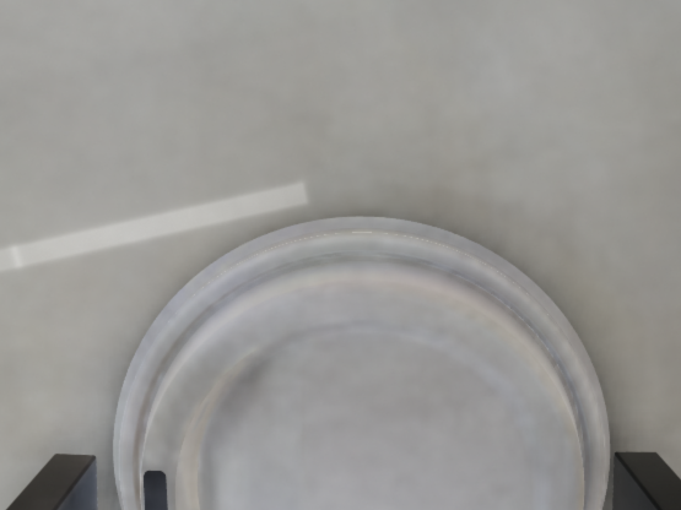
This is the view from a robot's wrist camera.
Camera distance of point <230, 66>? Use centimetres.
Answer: approx. 15.6 cm
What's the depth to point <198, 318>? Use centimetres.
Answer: approx. 15.6 cm
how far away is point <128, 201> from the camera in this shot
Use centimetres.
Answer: approx. 16.0 cm
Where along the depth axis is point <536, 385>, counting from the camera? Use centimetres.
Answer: approx. 14.6 cm
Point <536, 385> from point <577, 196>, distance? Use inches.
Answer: approx. 1.4 in
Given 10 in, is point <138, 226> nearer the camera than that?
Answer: yes
